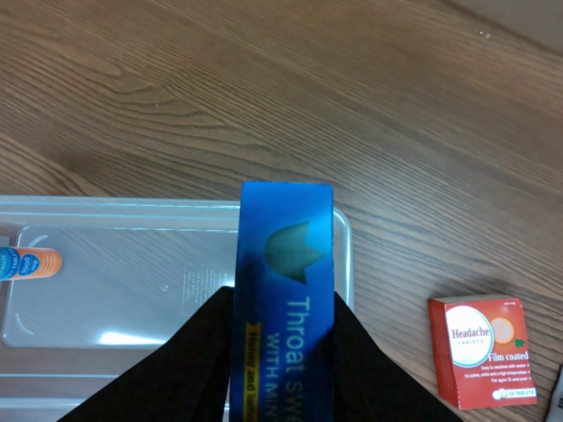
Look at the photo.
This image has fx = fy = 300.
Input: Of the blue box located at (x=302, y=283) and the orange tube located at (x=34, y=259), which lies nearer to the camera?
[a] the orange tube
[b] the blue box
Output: [b] the blue box
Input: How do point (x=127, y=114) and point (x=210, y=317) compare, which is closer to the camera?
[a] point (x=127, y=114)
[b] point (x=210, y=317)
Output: [b] point (x=210, y=317)
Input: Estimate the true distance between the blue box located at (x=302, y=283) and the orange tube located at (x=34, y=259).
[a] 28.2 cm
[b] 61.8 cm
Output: [a] 28.2 cm
